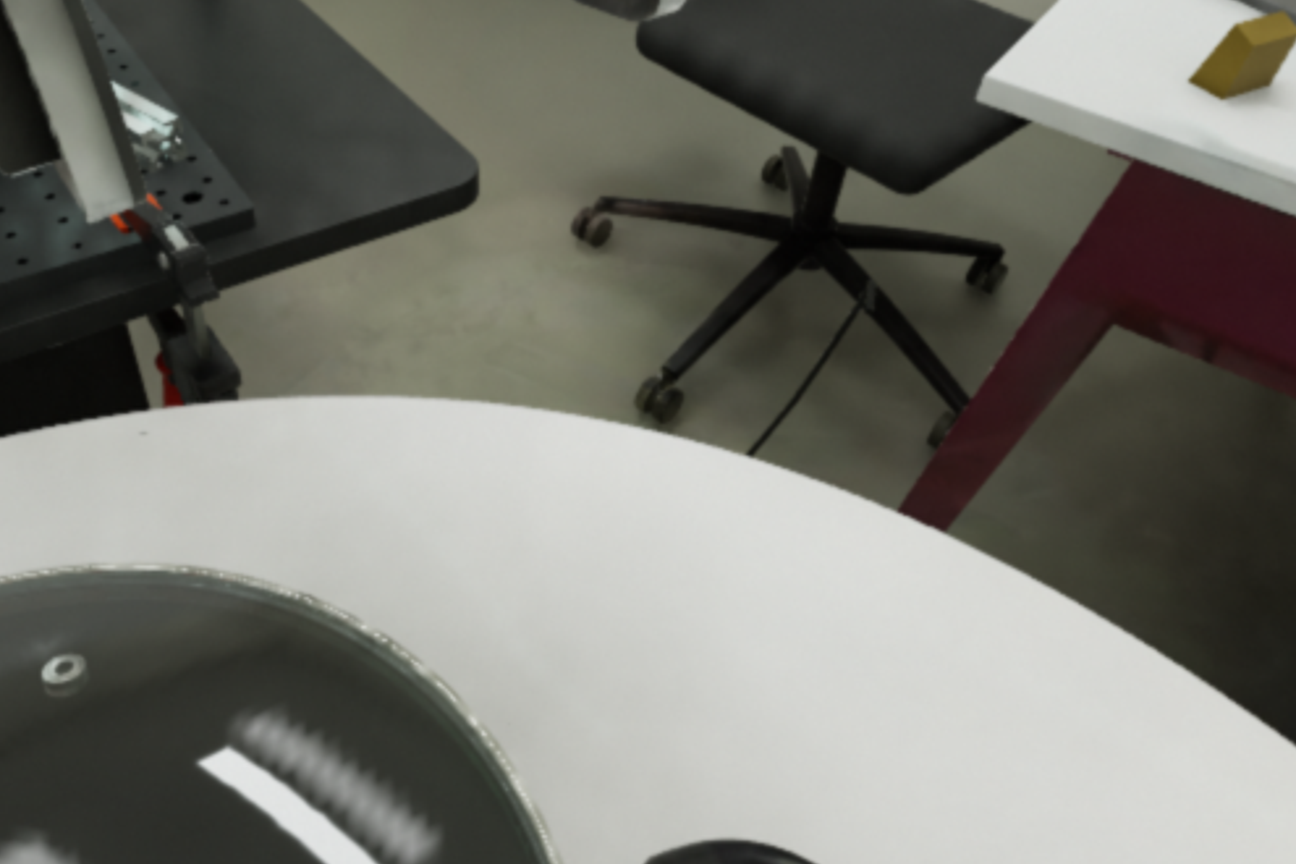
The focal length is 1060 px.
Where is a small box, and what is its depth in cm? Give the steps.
Location: (1229, 66)
Edge pixels: (1217, 96), (1285, 14)
Size in the image = sqrt((1285 - 1217)^2 + (96 - 14)^2) = 107 px
Actual size: about 7.9 cm
Distance = focal length * actual size / size in the image = 1060 * 7.9 / 107 = 78.3 cm
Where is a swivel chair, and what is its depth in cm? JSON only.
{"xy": [823, 32], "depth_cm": 144.0}
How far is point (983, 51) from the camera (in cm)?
143.2
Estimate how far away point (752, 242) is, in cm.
190.4
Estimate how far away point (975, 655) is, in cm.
42.0
